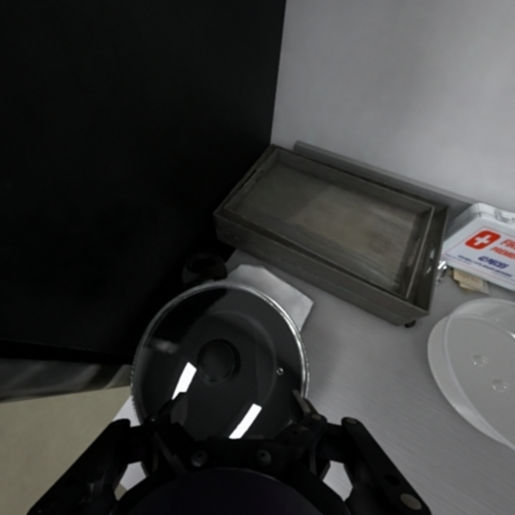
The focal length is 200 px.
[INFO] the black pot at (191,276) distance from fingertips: 22.0 cm
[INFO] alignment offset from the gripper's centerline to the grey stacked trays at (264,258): right 5.1 cm, up 19.2 cm
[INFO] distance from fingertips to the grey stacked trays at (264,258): 33.2 cm
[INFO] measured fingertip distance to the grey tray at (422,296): 40.0 cm
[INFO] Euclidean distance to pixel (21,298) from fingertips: 24.1 cm
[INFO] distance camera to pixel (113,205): 24.0 cm
